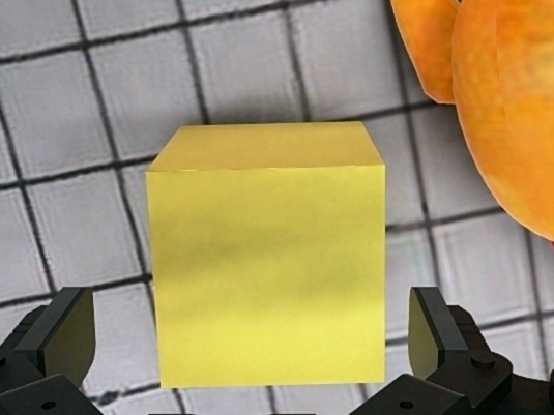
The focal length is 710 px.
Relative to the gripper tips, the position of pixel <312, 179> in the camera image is higher.
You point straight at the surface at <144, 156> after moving 4.7 centimeters left and 2.3 centimeters up.
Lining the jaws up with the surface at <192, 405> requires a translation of 3.2 centimeters left and 8.6 centimeters down.
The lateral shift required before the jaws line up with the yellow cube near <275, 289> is 0.6 centimeters right.
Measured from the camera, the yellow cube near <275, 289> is 21.5 centimeters away.
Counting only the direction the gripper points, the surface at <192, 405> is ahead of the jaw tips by 9.0 centimeters.
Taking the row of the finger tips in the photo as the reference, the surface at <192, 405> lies below it.
